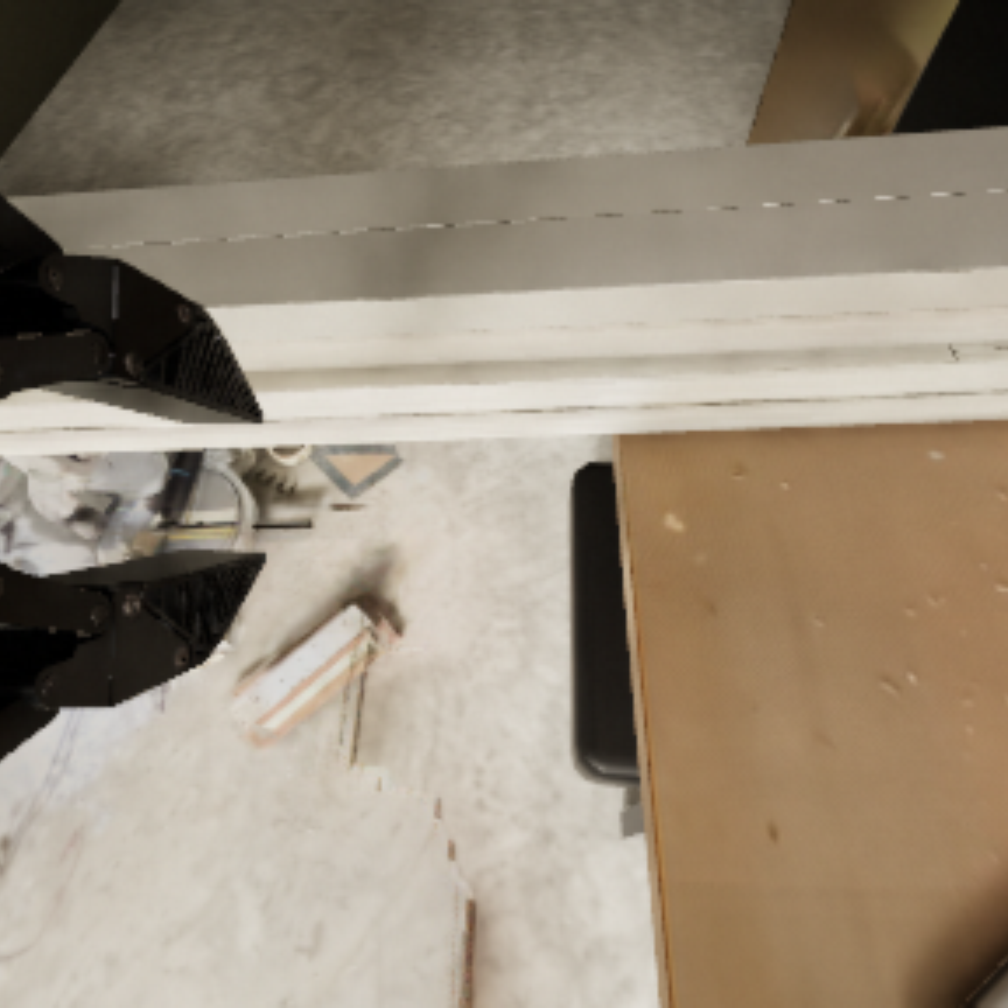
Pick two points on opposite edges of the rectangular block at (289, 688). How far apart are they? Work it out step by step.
True size ~ 28.5 cm
Opposite edges: (242, 725), (370, 626)
Size in the image = sqrt((370 - 242)**2 + (725 - 626)**2) = 162 px
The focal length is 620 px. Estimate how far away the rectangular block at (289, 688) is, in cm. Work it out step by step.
Depth = focal length * true size / size in the image = 620 * 28.5 / 162 = 109.1 cm
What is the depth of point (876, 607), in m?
0.257
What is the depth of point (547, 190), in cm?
28.3
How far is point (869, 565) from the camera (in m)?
0.266
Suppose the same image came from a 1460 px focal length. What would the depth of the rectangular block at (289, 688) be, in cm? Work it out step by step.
Depth = focal length * true size / size in the image = 1460 * 28.5 / 162 = 256.9 cm
